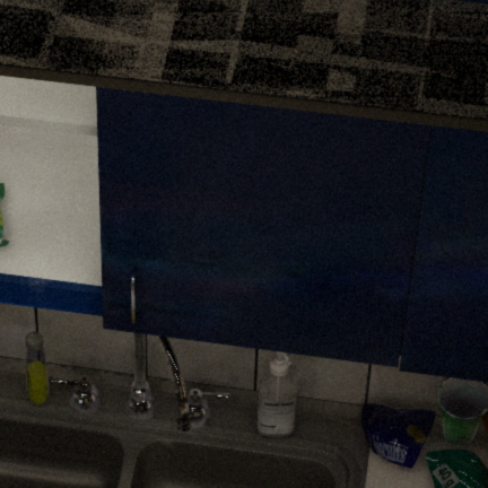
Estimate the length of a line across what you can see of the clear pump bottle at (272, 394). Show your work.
True size ≈ 6.4 cm
Opposite edges: (258, 394), (295, 394)
Size in the image = 295 - 258 = 37 px
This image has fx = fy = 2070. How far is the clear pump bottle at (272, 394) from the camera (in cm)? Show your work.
Distance from the camera = focal length × true size / size in the image = 2070 × 6.4 / 37 = 358.1 cm
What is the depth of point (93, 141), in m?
3.346
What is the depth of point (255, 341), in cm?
311.9
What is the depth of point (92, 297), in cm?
315.8
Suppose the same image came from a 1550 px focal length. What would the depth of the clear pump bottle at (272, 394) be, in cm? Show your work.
Distance from the camera = focal length × true size / size in the image = 1550 × 6.4 / 37 = 268.1 cm
